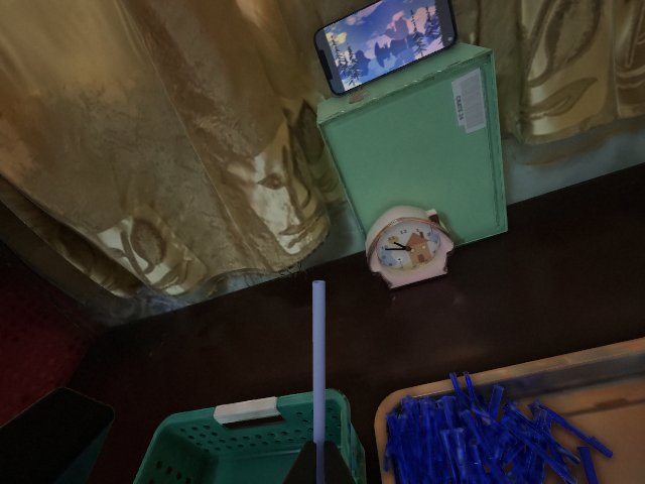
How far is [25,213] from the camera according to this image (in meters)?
0.47

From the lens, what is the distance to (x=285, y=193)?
1.383 feet

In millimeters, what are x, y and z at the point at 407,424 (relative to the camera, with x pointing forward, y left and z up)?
(294, -79, -168)

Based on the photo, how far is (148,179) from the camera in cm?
47.1

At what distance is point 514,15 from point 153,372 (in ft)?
2.25

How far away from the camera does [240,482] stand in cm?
33.3

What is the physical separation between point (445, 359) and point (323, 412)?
0.31 m

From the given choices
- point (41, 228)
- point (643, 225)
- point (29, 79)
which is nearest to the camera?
point (29, 79)

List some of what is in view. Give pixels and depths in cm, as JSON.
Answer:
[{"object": "pale pink alarm clock", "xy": [399, 234], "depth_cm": 41.7}, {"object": "pale blue refill", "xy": [317, 424], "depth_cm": 8.6}, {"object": "phone", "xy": [383, 29], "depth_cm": 38.3}, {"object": "mint green box", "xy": [432, 152], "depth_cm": 39.7}]

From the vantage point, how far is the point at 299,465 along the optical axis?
7.4 centimetres

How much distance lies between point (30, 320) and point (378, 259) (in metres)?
0.61

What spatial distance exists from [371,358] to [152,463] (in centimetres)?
25.1

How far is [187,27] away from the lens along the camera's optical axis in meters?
0.30

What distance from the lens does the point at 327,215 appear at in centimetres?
49.0

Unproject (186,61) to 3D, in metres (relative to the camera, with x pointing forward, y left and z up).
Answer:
(0.315, 0.135, 0.180)

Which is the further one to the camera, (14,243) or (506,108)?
(14,243)

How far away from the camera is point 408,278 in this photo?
452mm

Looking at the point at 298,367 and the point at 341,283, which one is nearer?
the point at 298,367
